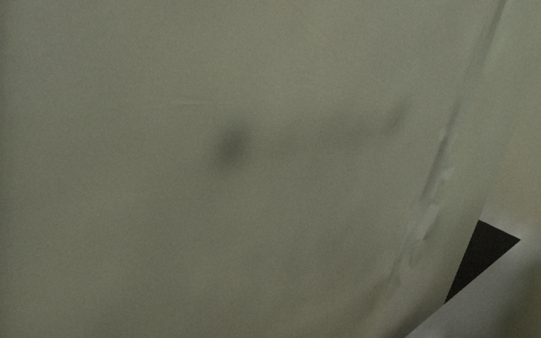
distance camera the spot at (x=191, y=260)
No need to be exact.
~97 cm
Is it the spot at (x=363, y=169) or the spot at (x=170, y=251) that's closer to the camera?
the spot at (x=170, y=251)
Say the depth of the spot at (x=369, y=327). No need to be exact.
~191 cm
Assess if the spot at (x=420, y=258) is at a larger distance from the camera than the spot at (x=282, y=79).
yes
how far away is the spot at (x=265, y=115) from the camera in this shot
No need to be exact.
~95 cm
